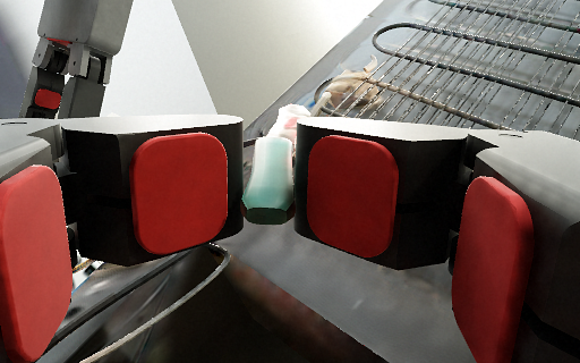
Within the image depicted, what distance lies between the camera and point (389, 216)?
0.11 m

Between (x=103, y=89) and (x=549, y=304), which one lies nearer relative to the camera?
(x=549, y=304)

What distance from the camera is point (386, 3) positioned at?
500mm

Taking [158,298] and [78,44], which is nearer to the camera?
[158,298]

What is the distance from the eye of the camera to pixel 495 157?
0.09m

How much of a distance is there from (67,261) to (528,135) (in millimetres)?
120

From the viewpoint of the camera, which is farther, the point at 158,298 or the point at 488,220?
the point at 158,298

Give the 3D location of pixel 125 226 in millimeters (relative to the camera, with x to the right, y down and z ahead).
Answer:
(-45, 12, 113)

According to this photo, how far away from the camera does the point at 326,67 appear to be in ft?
1.45

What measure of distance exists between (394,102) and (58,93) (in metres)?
0.53

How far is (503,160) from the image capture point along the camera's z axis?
0.08 m

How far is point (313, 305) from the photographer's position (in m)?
0.28

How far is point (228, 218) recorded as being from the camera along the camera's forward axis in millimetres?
136

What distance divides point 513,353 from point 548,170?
33 millimetres

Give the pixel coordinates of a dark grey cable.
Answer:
(151, 273)

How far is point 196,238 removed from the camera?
0.13 m

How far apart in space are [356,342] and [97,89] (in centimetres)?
48.7

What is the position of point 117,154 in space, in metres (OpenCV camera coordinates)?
(-0.045, -0.007, 0.108)
